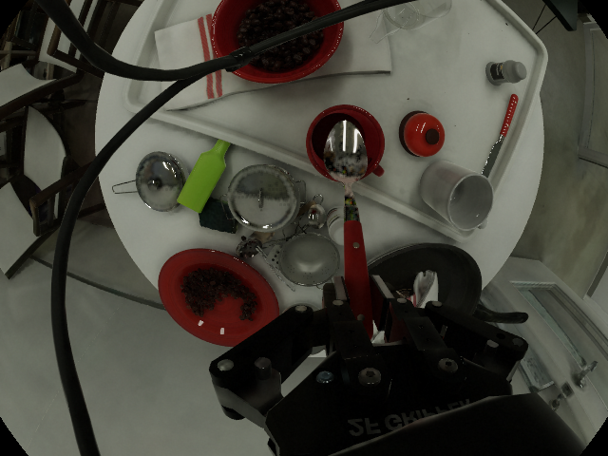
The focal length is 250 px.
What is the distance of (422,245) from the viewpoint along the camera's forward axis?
13.55 inches

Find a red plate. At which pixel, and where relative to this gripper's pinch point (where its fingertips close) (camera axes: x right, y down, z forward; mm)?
(183, 263), offset (-256, 24, 254)

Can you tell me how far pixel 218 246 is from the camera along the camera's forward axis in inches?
16.47

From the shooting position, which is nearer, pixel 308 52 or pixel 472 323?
pixel 472 323

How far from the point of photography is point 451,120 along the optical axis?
1.029 feet

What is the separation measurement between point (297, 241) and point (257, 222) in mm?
78

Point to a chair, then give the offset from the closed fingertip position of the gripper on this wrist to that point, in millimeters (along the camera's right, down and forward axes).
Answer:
[42,151], offset (-1255, -399, 476)

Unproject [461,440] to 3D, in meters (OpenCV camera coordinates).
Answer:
(0.024, 0.032, 0.022)

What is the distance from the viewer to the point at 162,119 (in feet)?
0.98

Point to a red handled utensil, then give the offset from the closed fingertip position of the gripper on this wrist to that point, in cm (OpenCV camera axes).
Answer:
(346,161), offset (0.4, -10.4, 5.8)

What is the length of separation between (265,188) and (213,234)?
0.472ft

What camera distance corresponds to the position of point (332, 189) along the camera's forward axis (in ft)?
1.22

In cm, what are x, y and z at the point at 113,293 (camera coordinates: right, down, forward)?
(-70.8, 24.2, 70.3)

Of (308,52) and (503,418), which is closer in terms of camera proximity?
(503,418)

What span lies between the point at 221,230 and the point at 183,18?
359mm

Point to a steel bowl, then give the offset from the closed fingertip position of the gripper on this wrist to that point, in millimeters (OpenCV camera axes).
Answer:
[299,260], offset (-42, 14, 255)

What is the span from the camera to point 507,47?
24.3 cm

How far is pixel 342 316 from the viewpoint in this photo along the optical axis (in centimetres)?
10.5

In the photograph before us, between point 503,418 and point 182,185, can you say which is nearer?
point 503,418

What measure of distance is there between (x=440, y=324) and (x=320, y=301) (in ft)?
1.23

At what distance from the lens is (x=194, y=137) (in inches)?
13.39
